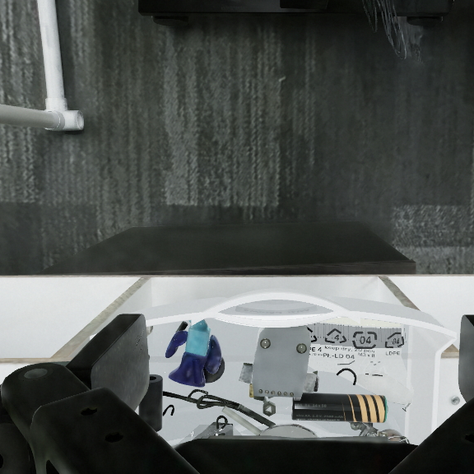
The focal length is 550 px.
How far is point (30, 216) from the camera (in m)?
1.211
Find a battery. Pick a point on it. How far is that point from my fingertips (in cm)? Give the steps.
Where the fingertips would meet: pixel (303, 330), depth ≈ 16.4 cm
Battery: pixel (373, 404), depth ≈ 28.8 cm
Ahead = object depth - fingertip depth = 28.8 - 16.4 = 12.4 cm
Right of the fingertips ≈ 3.4 cm
Down from the fingertips ≈ 5.9 cm
Distance = sqrt(ahead^2 + right^2 + down^2) = sqrt(12.4^2 + 3.4^2 + 5.9^2) = 14.1 cm
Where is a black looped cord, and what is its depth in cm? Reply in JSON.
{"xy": [200, 406], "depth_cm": 29.0}
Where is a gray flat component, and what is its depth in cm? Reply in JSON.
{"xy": [281, 346], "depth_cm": 27.6}
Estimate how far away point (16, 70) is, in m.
1.167
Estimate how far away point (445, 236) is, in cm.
127.2
